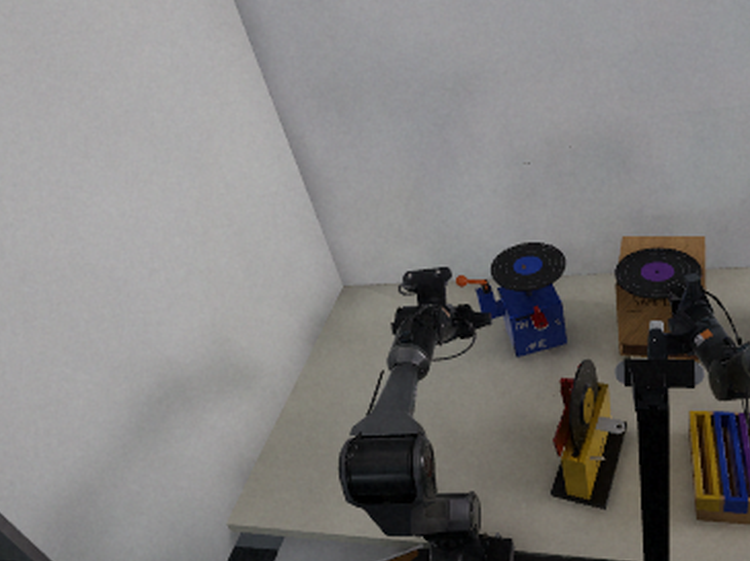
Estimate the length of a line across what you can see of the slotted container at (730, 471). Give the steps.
True span ≈ 18.0 cm
Opposite edges: (727, 411), (737, 523)
Span in pixels = √((737 - 727)² + (523 - 411)²) = 112 px
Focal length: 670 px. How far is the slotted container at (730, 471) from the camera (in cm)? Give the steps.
Depth = focal length × true span / span in pixels = 670 × 18.0 / 112 = 107.7 cm
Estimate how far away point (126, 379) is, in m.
1.03
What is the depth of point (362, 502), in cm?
75.6
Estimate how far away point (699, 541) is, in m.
1.03
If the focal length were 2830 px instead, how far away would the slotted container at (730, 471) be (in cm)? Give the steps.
Depth = focal length × true span / span in pixels = 2830 × 18.0 / 112 = 454.8 cm
